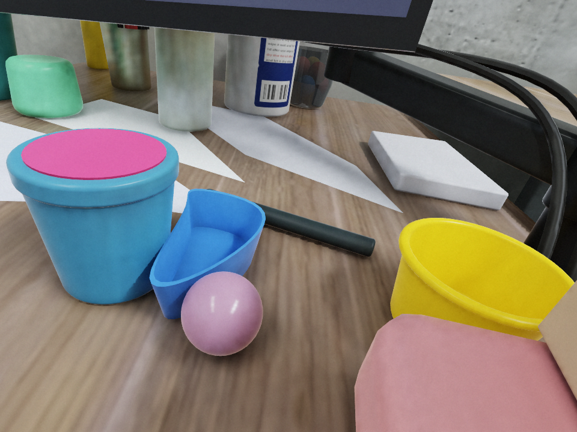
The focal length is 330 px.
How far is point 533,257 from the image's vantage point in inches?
7.39

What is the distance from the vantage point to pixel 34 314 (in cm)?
15.4

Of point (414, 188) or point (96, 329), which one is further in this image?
point (414, 188)

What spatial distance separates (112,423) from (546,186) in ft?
2.939

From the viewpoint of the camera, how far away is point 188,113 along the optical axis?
388 millimetres

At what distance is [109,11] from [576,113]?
0.362 metres

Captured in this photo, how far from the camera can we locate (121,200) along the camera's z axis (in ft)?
0.430

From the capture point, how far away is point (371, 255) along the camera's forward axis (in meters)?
0.245

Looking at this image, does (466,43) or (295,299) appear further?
(466,43)

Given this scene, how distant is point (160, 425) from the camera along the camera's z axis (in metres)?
0.125

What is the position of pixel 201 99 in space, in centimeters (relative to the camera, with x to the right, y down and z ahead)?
(-10.6, -14.1, 38.9)

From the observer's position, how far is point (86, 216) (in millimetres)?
131

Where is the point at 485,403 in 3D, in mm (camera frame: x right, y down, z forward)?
(55, 52, 95)

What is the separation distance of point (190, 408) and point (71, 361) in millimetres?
58

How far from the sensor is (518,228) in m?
0.321

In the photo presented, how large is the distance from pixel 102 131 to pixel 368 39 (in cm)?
18.0

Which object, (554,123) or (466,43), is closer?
(554,123)
